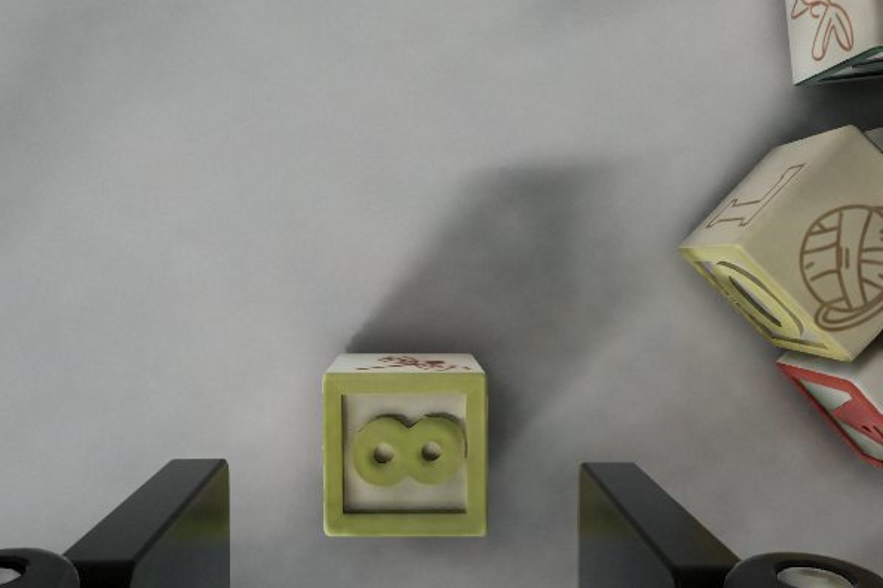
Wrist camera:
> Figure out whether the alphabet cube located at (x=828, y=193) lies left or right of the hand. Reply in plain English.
Right, no doubt.
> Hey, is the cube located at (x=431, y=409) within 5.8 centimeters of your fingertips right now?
Yes.
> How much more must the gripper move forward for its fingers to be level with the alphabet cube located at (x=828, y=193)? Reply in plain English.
3.8 centimeters in the pointing direction.
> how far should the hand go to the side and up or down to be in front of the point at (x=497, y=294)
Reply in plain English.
About 2.0 centimeters right and 3.0 centimeters up.
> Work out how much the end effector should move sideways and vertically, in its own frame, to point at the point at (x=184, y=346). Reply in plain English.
To center the point at (x=184, y=346) on the tool axis, the gripper moves 4.8 centimeters left and 1.8 centimeters up.
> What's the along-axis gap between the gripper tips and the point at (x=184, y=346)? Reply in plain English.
It's 6.9 centimeters.
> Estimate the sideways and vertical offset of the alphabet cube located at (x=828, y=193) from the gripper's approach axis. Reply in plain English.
Move the gripper 7.6 centimeters right and 4.9 centimeters up.
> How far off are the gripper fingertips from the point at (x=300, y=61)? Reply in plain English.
I estimate 10.8 centimeters.
